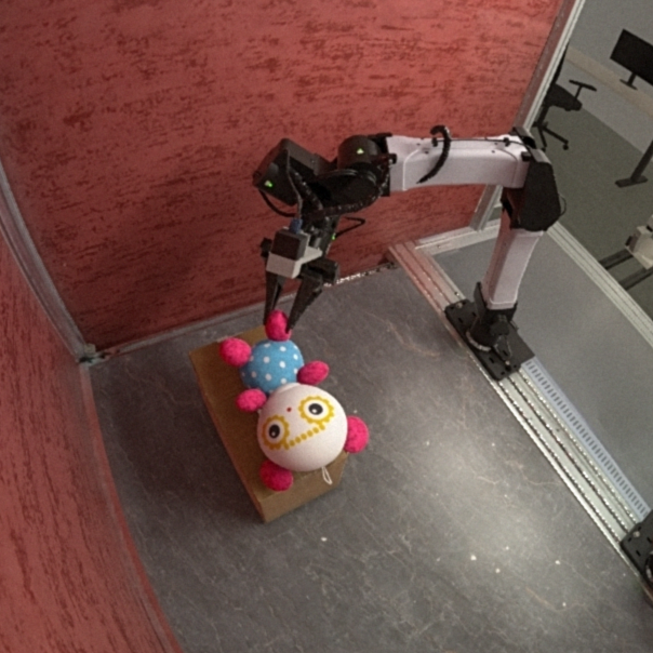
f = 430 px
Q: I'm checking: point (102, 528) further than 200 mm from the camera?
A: yes
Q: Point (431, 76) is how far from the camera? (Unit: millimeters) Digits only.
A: 637
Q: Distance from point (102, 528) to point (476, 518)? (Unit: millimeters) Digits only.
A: 591
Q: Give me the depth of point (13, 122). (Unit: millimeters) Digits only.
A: 413
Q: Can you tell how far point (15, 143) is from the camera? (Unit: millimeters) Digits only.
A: 436
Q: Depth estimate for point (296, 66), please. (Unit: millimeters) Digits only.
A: 537
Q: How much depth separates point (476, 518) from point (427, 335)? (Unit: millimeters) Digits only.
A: 217
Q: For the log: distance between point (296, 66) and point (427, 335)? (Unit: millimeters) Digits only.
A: 567
